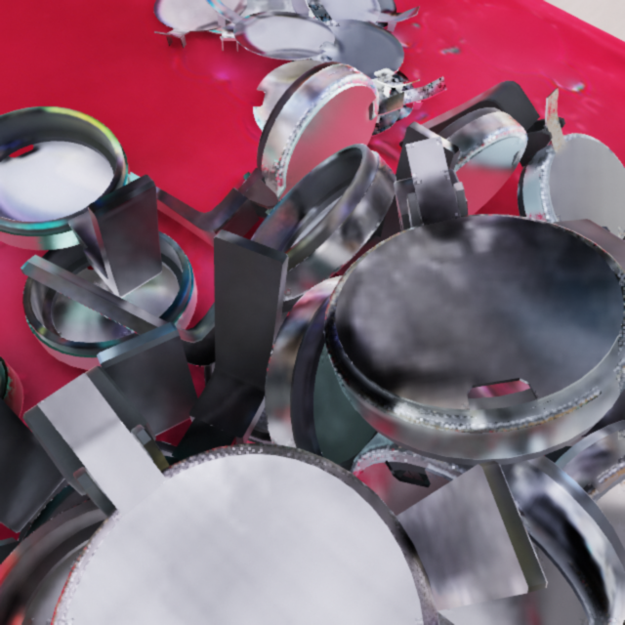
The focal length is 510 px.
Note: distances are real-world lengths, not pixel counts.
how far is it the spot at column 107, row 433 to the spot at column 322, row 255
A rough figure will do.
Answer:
9 cm.
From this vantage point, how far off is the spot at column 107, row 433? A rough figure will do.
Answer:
10 cm.
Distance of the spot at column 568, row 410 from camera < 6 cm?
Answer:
Nope.
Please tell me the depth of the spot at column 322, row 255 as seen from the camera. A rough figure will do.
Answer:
17 cm.
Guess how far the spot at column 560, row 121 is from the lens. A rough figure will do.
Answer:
24 cm.
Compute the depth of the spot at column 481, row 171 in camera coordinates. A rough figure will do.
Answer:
22 cm.
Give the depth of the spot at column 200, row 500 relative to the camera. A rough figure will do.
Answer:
10 cm.
